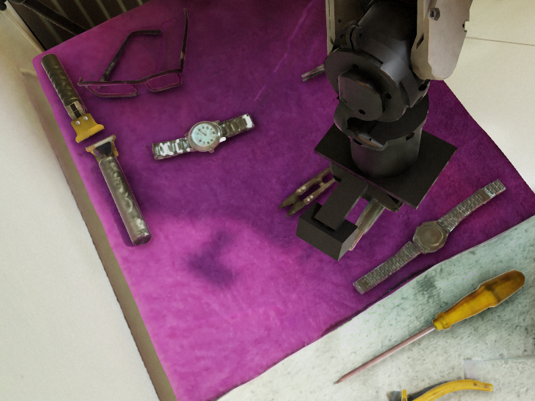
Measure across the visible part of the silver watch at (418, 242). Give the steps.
Actual size ≈ 20.0 cm
Edges: (354, 286), (504, 186)
Size in pixels = √((504 − 354)² + (286 − 186)²) = 180 px
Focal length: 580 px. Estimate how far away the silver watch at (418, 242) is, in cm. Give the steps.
Distance from the camera = focal length × actual size ÷ size in pixels = 580 × 20.0 ÷ 180 = 64.4 cm
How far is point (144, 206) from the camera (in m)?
0.68
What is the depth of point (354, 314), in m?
0.61
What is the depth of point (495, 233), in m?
0.62
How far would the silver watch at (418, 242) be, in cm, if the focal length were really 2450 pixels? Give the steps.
Distance from the camera = focal length × actual size ÷ size in pixels = 2450 × 20.0 ÷ 180 = 272.2 cm
